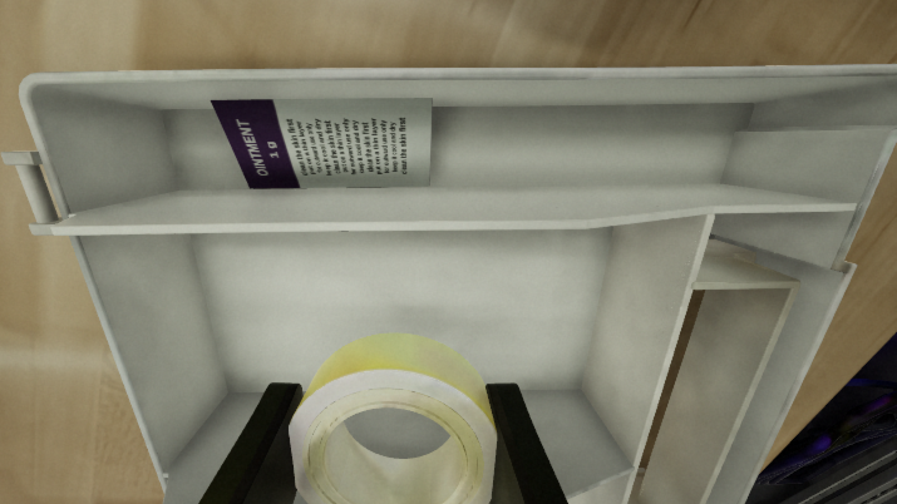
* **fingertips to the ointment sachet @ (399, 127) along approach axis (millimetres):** 43
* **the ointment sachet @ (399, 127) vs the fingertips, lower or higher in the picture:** higher
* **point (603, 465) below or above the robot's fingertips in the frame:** below
